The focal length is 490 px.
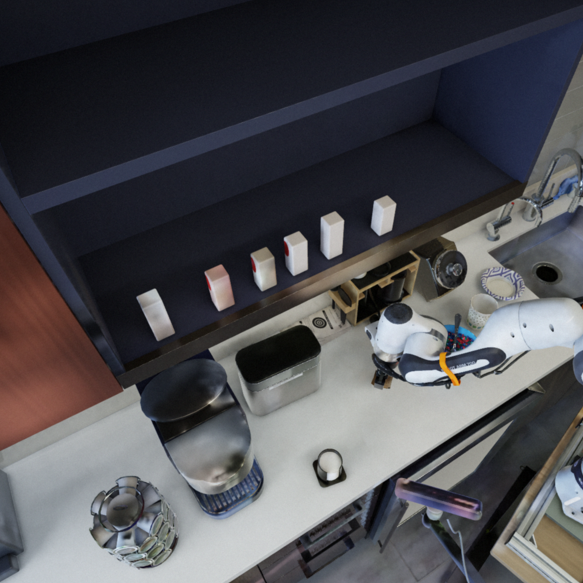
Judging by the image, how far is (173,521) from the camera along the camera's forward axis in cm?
124.8

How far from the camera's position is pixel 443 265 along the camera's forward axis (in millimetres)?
1616

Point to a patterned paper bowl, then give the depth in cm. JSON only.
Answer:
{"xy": [502, 287], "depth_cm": 177.2}

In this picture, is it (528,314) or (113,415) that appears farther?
(113,415)

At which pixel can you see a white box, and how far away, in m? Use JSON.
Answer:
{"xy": [382, 222], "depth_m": 1.049}

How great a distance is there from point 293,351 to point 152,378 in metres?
0.39

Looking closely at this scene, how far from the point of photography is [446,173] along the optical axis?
1.21 metres

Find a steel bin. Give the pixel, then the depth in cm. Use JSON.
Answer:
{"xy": [297, 360], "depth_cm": 137.2}

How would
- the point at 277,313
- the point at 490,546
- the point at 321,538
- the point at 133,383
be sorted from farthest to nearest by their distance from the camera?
1. the point at 490,546
2. the point at 321,538
3. the point at 277,313
4. the point at 133,383

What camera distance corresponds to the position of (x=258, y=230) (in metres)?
1.10

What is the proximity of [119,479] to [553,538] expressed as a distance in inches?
47.19

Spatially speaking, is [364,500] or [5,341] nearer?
[5,341]

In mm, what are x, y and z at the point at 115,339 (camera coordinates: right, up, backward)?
(-332, -90, -937)

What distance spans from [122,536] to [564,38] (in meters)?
1.37

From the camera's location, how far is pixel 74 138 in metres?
0.64

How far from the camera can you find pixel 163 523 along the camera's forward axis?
1.16 metres

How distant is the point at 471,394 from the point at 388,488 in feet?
1.27

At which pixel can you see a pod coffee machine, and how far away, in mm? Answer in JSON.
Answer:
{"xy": [185, 432], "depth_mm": 1143}

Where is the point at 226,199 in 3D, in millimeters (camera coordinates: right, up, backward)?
(-154, 217, -1174)

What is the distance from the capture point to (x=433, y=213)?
111.9cm

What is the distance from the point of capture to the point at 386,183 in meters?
1.19
